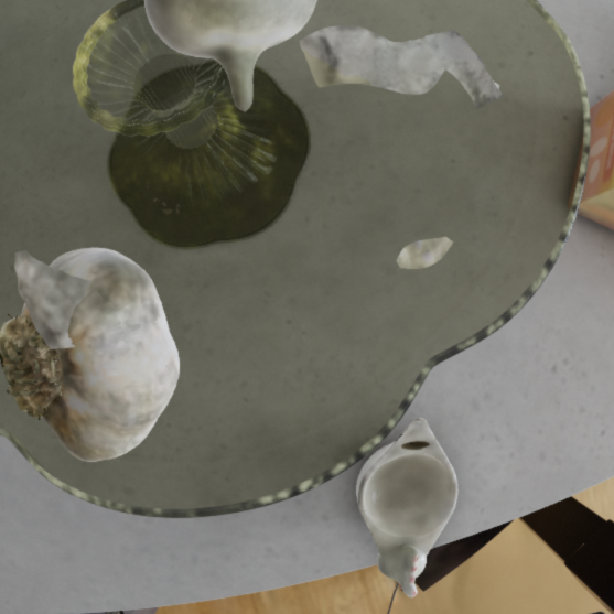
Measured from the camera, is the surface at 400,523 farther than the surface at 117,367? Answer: Yes
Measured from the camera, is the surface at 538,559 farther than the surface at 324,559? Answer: Yes
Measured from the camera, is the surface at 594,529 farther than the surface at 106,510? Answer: Yes
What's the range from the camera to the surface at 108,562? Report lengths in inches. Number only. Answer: 11
